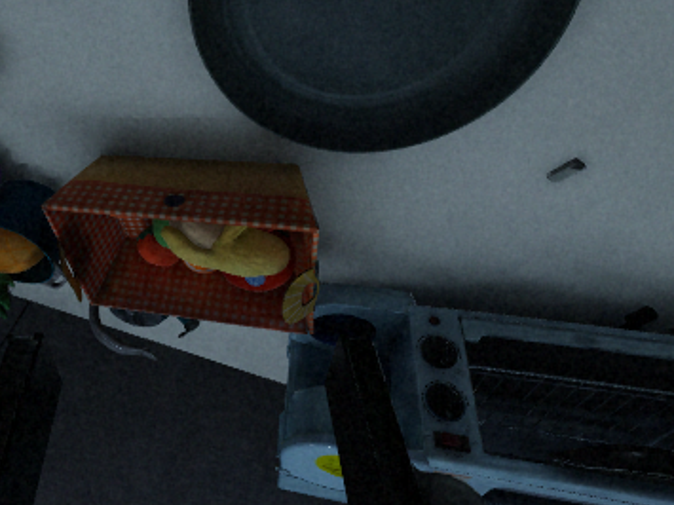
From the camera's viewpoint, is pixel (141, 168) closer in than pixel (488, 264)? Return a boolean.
true
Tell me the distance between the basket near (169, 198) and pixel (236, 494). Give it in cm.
That's roughly 99 cm.
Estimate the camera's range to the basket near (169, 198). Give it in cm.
About 42 cm from the camera.
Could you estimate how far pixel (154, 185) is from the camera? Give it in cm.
Estimated at 44 cm.
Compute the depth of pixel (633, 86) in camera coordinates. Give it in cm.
44 cm from the camera.
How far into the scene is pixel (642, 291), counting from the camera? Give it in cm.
The camera is 65 cm from pixel (642, 291).
